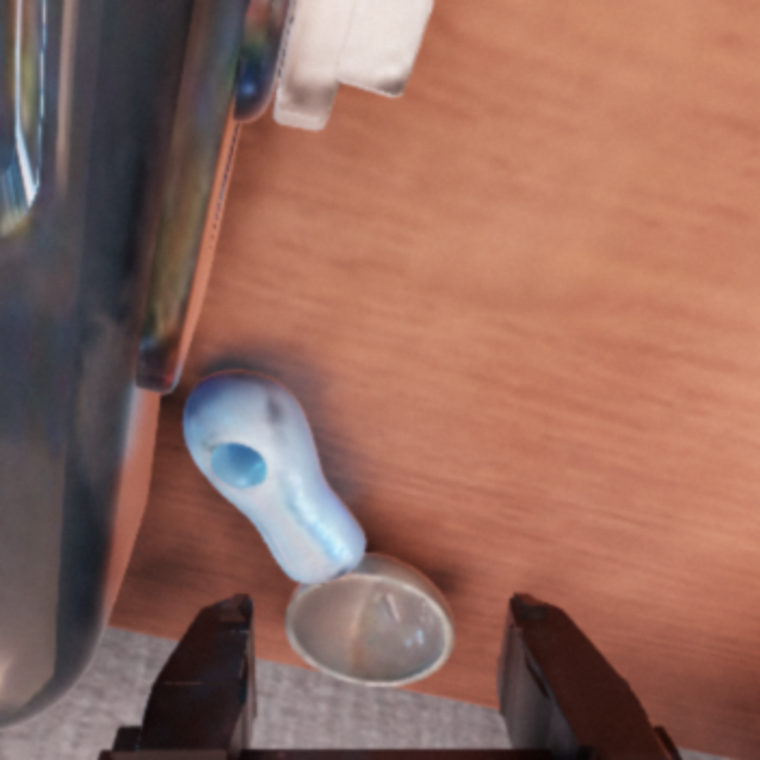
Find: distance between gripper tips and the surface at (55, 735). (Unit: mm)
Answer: The distance from the fingertips to the surface at (55, 735) is 84 millimetres.
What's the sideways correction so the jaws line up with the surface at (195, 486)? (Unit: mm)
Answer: I need to move sideways to line up with the surface at (195, 486), and the move is 38 millimetres left.
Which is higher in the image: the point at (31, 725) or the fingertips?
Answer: In the image, the fingertips appear higher than the point at (31, 725).
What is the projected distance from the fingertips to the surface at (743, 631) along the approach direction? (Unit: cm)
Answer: The axial distance from the jaws to the surface at (743, 631) is 1.7 centimetres.
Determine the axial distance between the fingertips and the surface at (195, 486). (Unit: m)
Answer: Ignoring sideways offset, the surface at (195, 486) is ahead of the fingertips along the gripper's axis by 0.009 metres.
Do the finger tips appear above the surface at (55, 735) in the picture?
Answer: Yes.
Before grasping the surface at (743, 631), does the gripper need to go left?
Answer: No.
